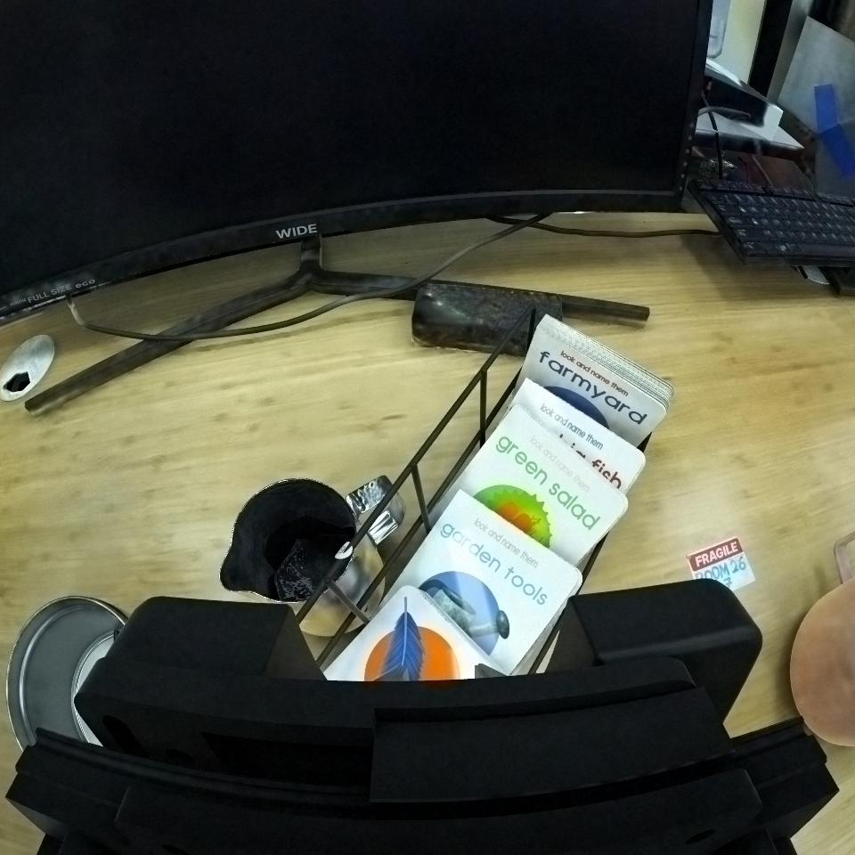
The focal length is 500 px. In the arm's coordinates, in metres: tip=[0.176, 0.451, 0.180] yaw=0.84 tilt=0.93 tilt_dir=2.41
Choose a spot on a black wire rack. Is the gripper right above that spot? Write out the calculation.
Black wire rack: at (349, 549)
Spot straight below the gripper: (444, 686)
Gap right in the image ≈ -0.038 m
Gap up in the image ≈ 0.057 m
Image right, in the arm's axes = (cos(yaw), sin(yaw)) = (cos(0.84), sin(0.84)) = (0.667, 0.745)
Image up, in the arm's axes = (-sin(yaw), cos(yaw)) = (-0.745, 0.667)
Move = gap right × image right + gap up × image up = -0.038 × (0.667, 0.745) + 0.057 × (-0.745, 0.667) = (-0.068, 0.010) m
Goal = tip + move = (0.176, 0.451) + (-0.068, 0.010) = (0.108, 0.461) m
Distance to move = √((-0.068)² + 0.010²) = 0.069 m
Lined up (within 0.02 m)? 0.069 ≥ 0.02, so no
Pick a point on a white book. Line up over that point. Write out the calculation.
White book: at (577, 426)
Spot straight below the gripper: (444, 686)
Gap right in the image ≈ 0.084 m
Gap up in the image ≈ 0.137 m
Image right, in the arm's axes = (cos(yaw), sin(yaw)) = (cos(0.84), sin(0.84)) = (0.667, 0.745)
Image up, in the arm's axes = (-sin(yaw), cos(yaw)) = (-0.745, 0.667)
Move = gap right × image right + gap up × image up = 0.084 × (0.667, 0.745) + 0.137 × (-0.745, 0.667) = (-0.046, 0.154) m
Goal = tip + move = (0.176, 0.451) + (-0.046, 0.154) = (0.130, 0.605) m
Distance to move = √((-0.046)² + 0.154²) = 0.161 m
Lined up before the move (within 0.02 m)? 0.161 ≥ 0.02, so no
